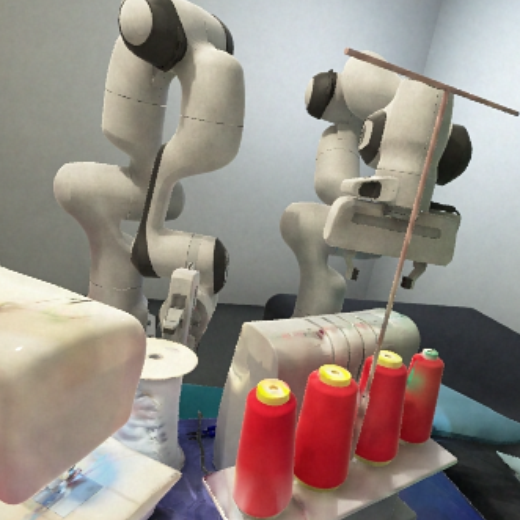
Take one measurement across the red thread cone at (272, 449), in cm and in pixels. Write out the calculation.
Real size ≈ 5.2 cm
Edges: (239, 448), (295, 451)
Size in the image = √((295 - 239)² + (451 - 448)²) = 56 px
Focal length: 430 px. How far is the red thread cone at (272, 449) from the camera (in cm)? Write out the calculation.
Distance from the camera = focal length · real size / size in the image = 430 · 5.2 / 56 = 39.9 cm
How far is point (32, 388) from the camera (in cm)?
32.1
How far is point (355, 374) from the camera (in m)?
0.585
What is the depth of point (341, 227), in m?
0.613
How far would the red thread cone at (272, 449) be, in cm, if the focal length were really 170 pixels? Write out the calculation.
Distance from the camera = focal length · real size / size in the image = 170 · 5.2 / 56 = 15.8 cm
